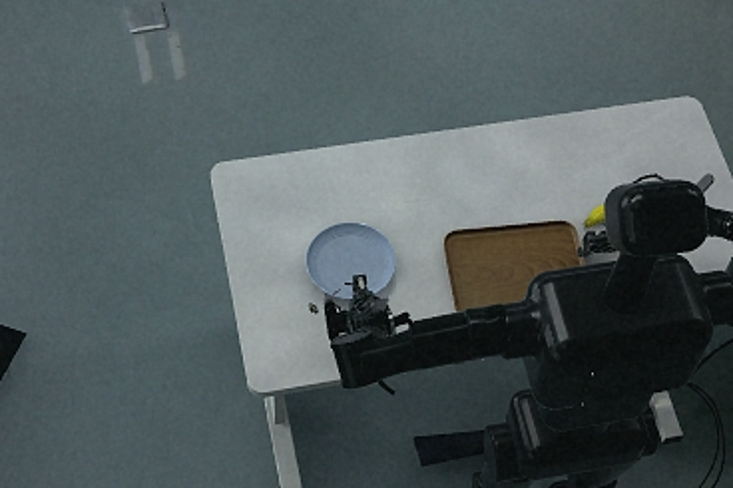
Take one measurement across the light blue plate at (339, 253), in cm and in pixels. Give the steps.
Actual size ≈ 20.0 cm
Edge pixels: (305, 260), (396, 260)
Apparent size = 396 - 305 = 91 px
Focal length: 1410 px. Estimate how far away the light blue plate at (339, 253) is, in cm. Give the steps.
Distance from the camera = focal length × actual size / apparent size = 1410 × 20.0 / 91 = 309.9 cm
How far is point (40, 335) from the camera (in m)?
3.783
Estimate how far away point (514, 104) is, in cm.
434.7
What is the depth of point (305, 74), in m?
4.337
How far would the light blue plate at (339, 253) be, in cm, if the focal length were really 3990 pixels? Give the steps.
Distance from the camera = focal length × actual size / apparent size = 3990 × 20.0 / 91 = 876.9 cm
